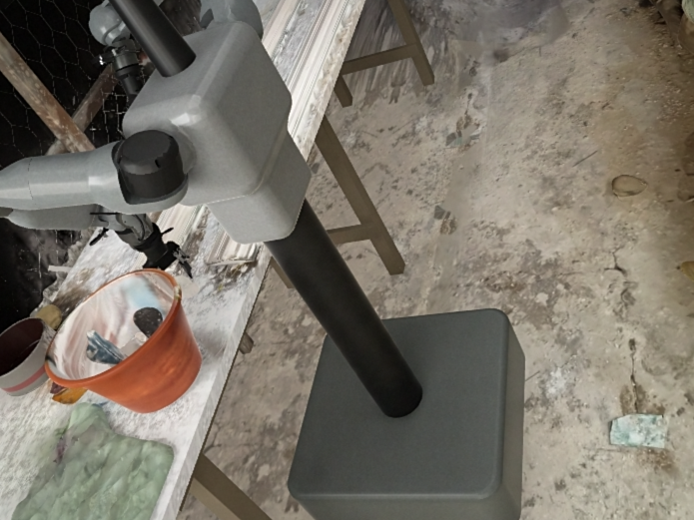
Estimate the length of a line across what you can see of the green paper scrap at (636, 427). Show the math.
Physical size ≈ 8.6 cm
Opposite edges: (636, 414), (636, 445)
Size in pixels = 445 - 414 = 31 px
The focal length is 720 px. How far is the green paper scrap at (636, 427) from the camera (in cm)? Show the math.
Depth = focal length × physical size / size in pixels = 720 × 8.6 / 31 = 199.7 cm
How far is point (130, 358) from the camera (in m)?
1.29
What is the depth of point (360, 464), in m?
1.87
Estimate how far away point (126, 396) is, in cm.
137.2
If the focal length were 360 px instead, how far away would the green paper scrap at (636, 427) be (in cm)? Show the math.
Depth = focal length × physical size / size in pixels = 360 × 8.6 / 31 = 99.9 cm
